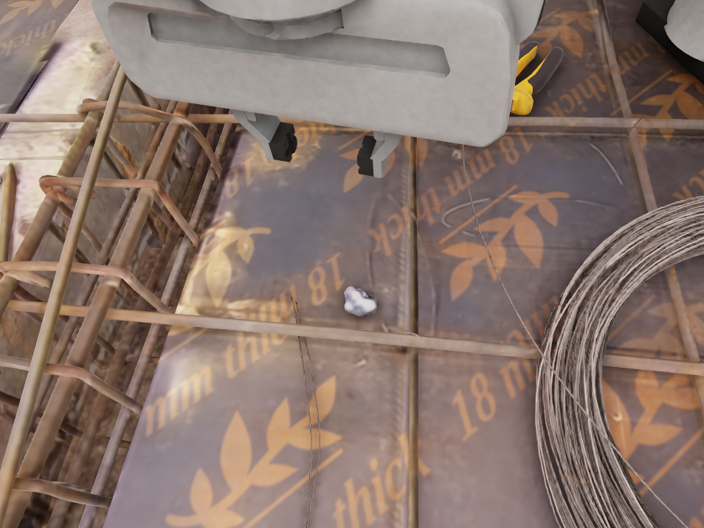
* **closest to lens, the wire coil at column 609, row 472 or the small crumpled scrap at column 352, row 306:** the wire coil
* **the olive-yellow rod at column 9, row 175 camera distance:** 67.5 cm
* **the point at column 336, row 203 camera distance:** 57.9 cm
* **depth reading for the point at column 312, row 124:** 64.6 cm
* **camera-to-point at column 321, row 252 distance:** 54.7 cm
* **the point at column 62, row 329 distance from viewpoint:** 67.2 cm
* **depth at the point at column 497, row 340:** 48.1 cm
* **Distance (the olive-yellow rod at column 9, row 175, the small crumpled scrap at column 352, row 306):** 50.6 cm
